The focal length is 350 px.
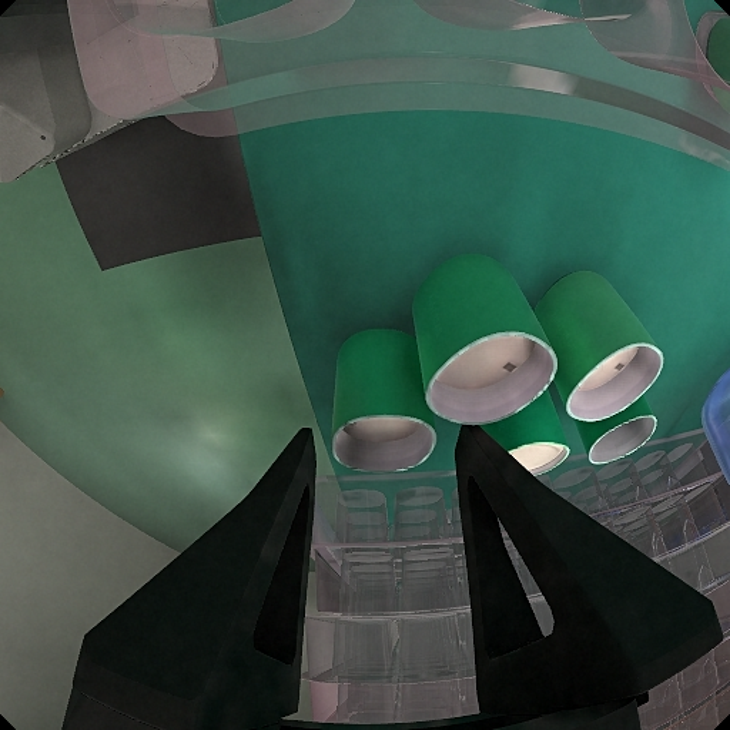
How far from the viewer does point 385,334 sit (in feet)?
0.331

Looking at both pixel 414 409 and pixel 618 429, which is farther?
pixel 618 429

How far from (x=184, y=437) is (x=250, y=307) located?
3.190ft

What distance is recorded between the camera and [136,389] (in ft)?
4.340

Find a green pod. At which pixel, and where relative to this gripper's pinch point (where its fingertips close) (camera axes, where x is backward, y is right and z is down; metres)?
(465,304), offset (0.025, 0.015, -0.034)

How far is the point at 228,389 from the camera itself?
51.52 inches

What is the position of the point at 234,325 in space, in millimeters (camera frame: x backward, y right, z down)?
(-1072, -424, -127)

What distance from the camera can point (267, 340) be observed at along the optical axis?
44.04 inches

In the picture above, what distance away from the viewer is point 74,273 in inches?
34.49

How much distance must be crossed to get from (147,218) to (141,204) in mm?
46

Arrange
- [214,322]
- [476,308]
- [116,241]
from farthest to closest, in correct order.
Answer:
[214,322] → [116,241] → [476,308]

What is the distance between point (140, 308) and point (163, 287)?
15.1cm

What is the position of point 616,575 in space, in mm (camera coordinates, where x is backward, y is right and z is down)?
(-33, 35, 29)

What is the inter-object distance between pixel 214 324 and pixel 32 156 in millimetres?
782

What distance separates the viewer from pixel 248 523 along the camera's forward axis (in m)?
0.053

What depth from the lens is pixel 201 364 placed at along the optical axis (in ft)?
3.946

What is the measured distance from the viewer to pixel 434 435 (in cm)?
8.7

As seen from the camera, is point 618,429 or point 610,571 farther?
point 618,429
